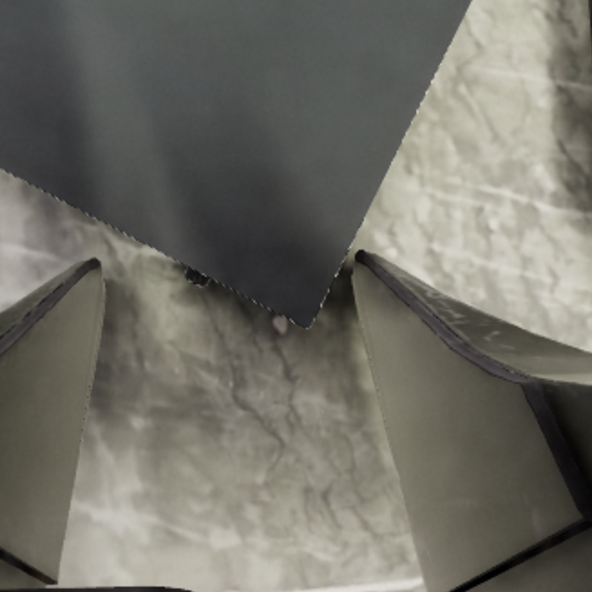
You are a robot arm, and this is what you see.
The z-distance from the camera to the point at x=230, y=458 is 6.5 inches.
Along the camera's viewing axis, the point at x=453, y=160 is 6.4 inches out.
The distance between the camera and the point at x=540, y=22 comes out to 6.4 inches.
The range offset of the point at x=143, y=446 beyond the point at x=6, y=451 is 2.8 inches.
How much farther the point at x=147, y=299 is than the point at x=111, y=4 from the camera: 1.3 inches.
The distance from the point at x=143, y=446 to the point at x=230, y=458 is 0.9 inches.
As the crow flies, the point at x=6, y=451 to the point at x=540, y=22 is 6.6 inches.
